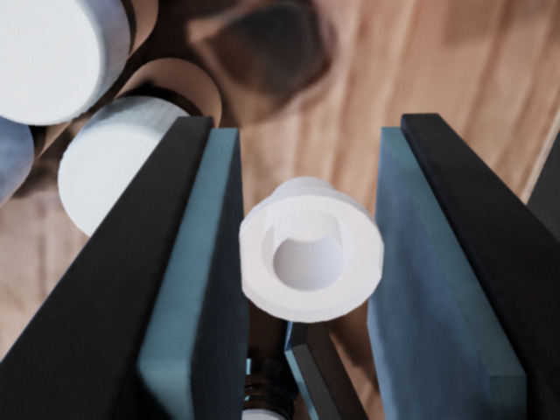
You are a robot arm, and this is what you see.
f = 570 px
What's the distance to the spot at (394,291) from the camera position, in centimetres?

5.7 cm.

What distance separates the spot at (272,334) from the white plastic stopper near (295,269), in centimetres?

9.6 cm.

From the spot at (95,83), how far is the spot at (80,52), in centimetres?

0.5 cm.

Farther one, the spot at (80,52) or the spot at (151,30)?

The spot at (151,30).

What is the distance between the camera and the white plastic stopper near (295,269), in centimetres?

6.9 cm.

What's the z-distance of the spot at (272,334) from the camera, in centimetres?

16.0 cm.

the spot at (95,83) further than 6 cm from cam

Yes.

